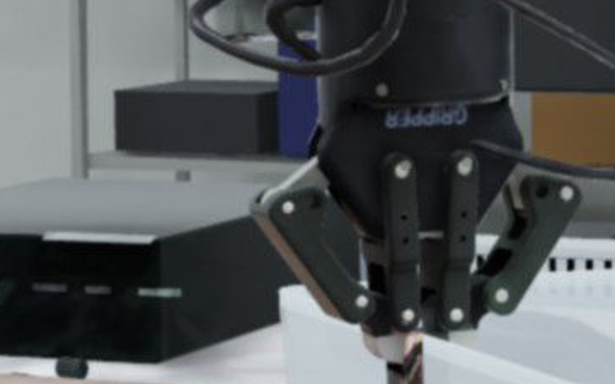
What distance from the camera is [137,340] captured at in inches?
81.69

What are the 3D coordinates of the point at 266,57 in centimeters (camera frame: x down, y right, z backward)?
(-4.8, -1.5, -125.5)

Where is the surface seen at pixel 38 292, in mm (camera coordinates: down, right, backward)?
(60, -161, -2097)

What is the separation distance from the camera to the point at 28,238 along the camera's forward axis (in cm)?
209.7

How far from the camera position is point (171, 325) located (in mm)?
2085

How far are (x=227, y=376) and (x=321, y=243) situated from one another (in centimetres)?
71.5

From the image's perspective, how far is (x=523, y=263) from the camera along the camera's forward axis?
135.1 centimetres

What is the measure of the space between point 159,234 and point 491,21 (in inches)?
31.31

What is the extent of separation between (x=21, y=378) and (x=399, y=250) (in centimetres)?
65.1

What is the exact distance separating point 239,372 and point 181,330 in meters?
0.070

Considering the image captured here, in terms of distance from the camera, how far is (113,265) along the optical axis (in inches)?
81.74

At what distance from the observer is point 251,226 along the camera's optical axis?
2.192 metres

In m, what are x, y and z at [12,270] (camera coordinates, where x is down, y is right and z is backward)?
(0.047, -0.177, -2.102)

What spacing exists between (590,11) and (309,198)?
112.1 cm

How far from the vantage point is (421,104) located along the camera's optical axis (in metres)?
1.312

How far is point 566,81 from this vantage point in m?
2.443

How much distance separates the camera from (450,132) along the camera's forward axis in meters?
1.338
